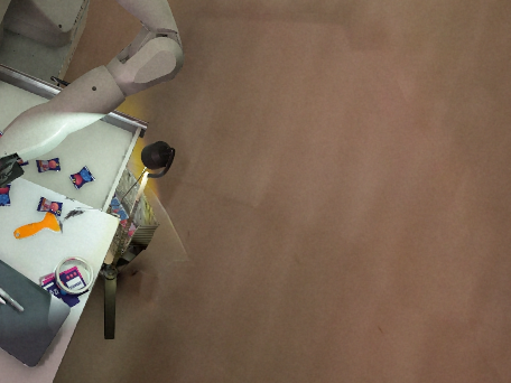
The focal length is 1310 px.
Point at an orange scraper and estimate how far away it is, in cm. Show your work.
Pixel: (31, 227)
Edges: (15, 229), (57, 221)
Span in the image = √((57 − 15)² + (229 − 221)²) = 43 px
Physical span ≈ 10.2 cm
Distance = focal length × physical span / span in the image = 1310 × 10.2 / 43 = 310.7 cm
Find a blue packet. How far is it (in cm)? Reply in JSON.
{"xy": [77, 178], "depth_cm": 332.2}
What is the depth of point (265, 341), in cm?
398.1
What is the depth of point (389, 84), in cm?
428.0
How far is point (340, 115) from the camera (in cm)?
422.0
